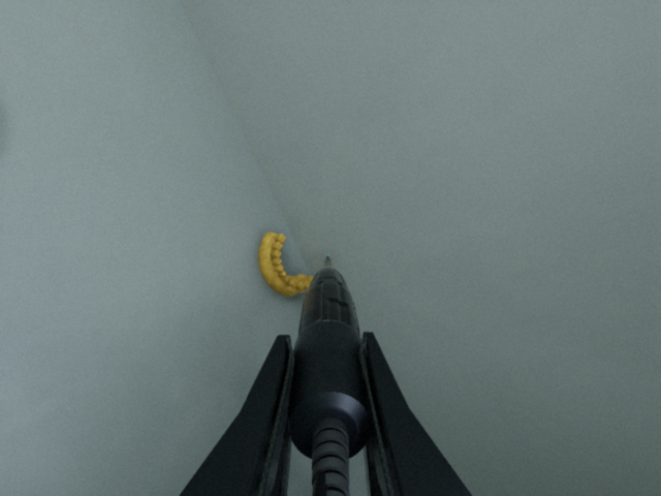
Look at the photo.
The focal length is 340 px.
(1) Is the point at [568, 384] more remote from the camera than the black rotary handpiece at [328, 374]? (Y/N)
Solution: Y.
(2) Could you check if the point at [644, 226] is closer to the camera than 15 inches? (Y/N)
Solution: Y.
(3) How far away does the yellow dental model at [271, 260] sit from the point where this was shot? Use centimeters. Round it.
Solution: About 28 centimeters.
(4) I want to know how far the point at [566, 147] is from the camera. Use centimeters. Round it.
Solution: About 18 centimeters.
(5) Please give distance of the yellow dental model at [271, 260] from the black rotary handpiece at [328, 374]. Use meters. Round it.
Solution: About 0.20 meters.
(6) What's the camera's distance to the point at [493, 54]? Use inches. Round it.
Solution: About 7 inches.
